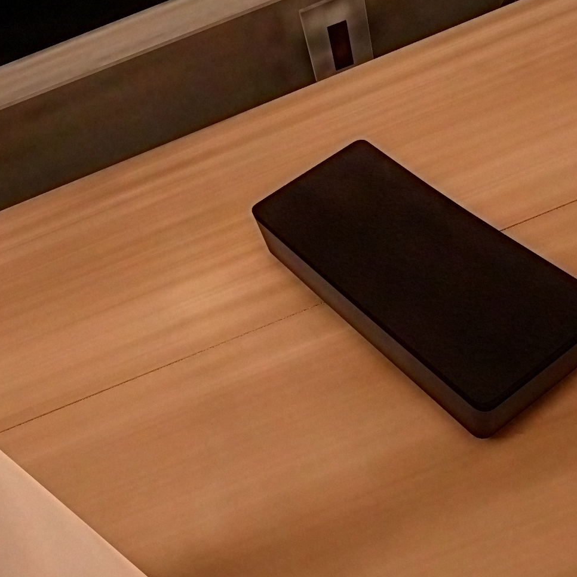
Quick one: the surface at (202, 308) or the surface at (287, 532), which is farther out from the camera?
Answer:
The surface at (202, 308).
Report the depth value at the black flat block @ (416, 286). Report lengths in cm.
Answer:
About 18.4 cm.
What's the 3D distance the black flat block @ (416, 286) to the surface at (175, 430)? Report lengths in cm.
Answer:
About 10.2 cm.
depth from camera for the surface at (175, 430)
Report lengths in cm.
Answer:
About 20.7 cm.
